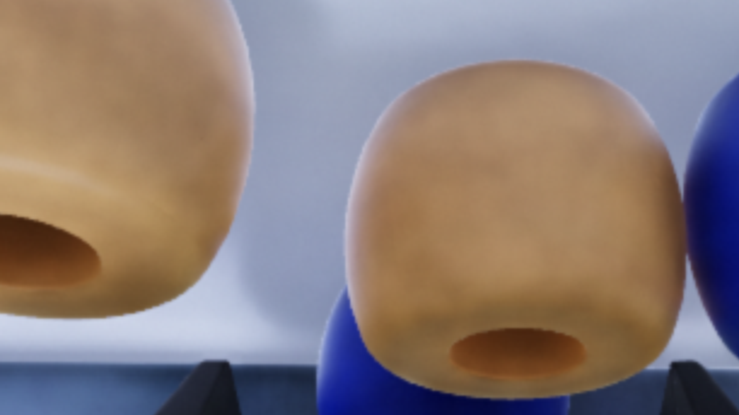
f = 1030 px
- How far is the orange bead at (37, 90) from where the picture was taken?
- 6.0 cm
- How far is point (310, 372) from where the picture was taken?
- 14.0 cm
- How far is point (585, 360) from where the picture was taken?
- 8.1 cm
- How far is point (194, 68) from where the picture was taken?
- 6.6 cm
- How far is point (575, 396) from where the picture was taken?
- 13.5 cm
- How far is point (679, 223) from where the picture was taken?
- 7.8 cm
